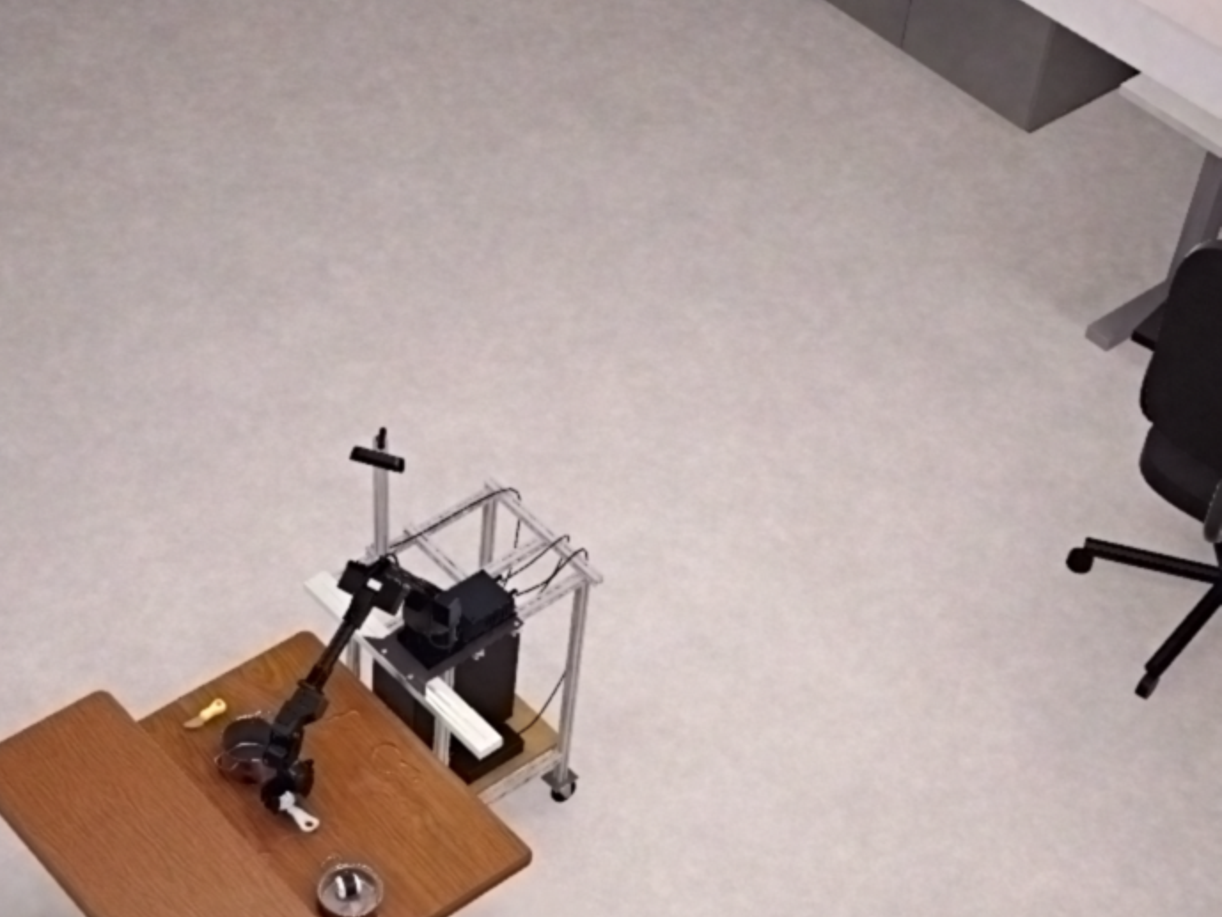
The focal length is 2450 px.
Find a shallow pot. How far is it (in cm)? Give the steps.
Position in the image: (330, 903)
Endpoints: (317, 886), (381, 898)
Apparent span = √((381 - 317)² + (898 - 886)²) = 65 px
Real span ≈ 10.1 cm
Distance = focal length × real span / apparent span = 2450 × 10.1 / 65 = 380.7 cm
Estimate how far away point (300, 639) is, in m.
4.203
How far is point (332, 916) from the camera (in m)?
3.785
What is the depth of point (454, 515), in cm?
437.6
